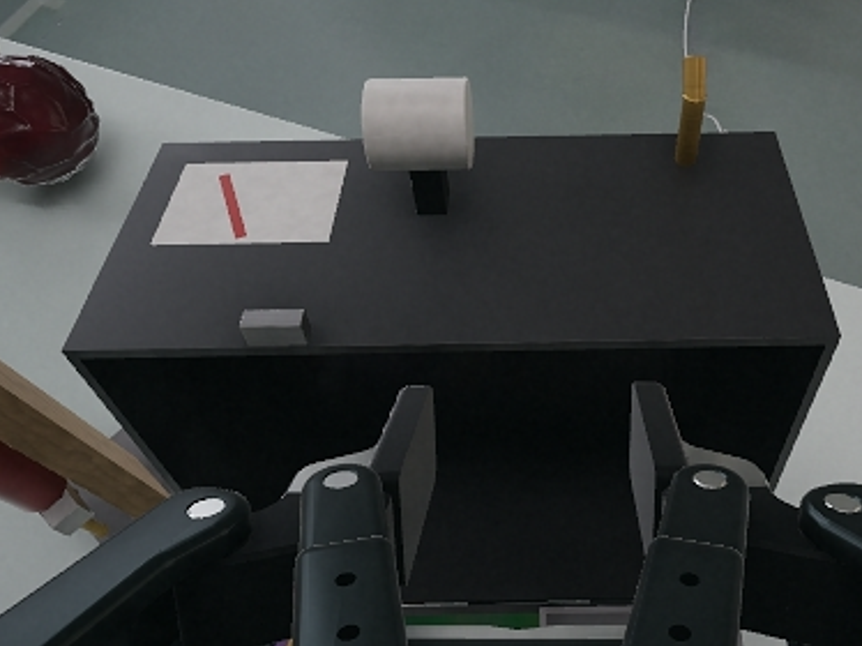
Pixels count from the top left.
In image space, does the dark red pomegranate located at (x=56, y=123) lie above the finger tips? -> yes
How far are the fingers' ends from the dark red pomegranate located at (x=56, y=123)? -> ~39.6 centimeters
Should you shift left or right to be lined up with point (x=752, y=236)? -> right
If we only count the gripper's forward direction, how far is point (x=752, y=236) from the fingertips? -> ~4.5 centimeters
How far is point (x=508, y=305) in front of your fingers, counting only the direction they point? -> ~2.6 centimeters
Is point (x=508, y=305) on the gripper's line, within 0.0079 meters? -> no
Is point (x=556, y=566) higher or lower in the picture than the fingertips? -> lower
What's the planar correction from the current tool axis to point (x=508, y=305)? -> left by 0.6 centimeters / up by 1.7 centimeters
